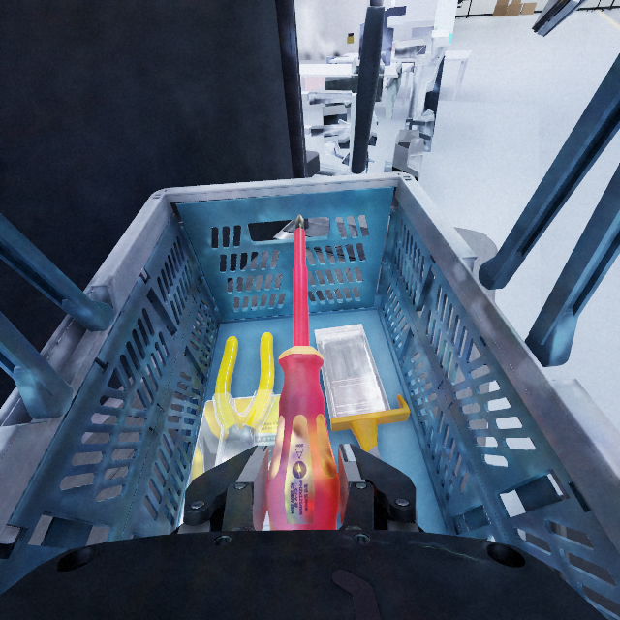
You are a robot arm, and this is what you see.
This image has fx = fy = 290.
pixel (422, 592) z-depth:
0.04 meters
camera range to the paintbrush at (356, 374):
0.25 meters
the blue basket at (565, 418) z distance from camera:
0.09 meters
